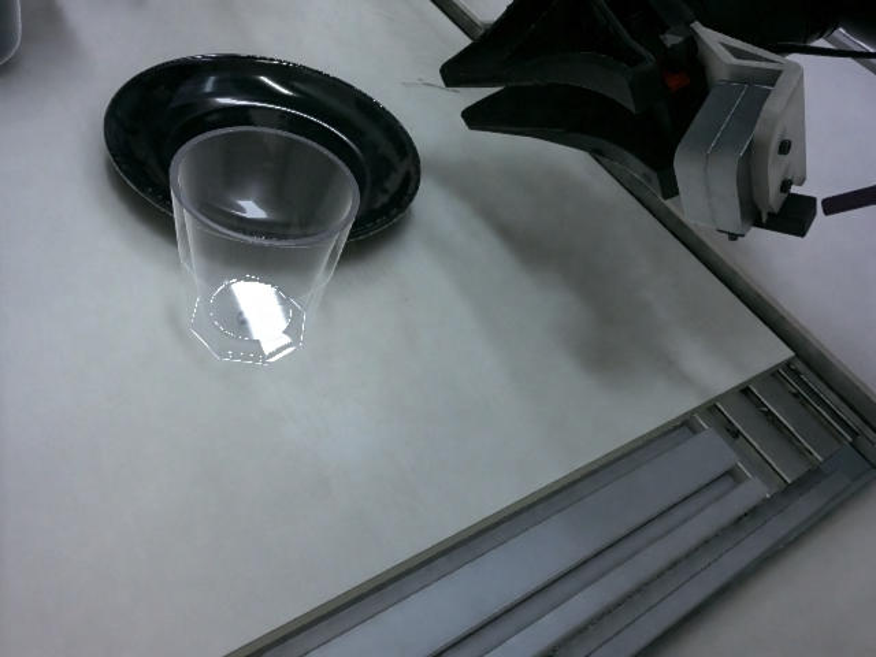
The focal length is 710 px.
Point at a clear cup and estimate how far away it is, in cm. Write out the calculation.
Pixel: (240, 210)
Opposite edges: (257, 127), (285, 354)
Span in the image = √((285 − 257)² + (354 − 127)²) = 229 px
Actual span ≈ 8.8 cm
Depth = focal length × actual span / span in the image = 710 × 8.8 / 229 = 27.3 cm
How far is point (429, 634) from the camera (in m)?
0.248
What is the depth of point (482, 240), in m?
0.382
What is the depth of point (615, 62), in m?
0.282
